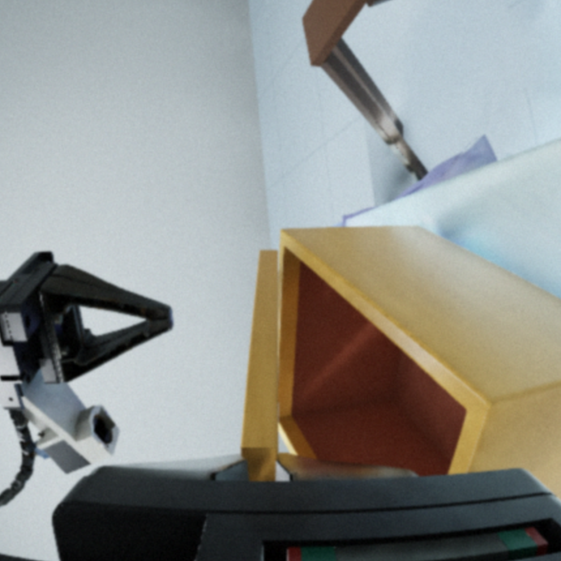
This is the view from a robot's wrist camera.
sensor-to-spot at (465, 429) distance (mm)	122
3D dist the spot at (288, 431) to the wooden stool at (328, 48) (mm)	1018
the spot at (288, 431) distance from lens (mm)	274
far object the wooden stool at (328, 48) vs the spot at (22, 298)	wooden stool at (328, 48)
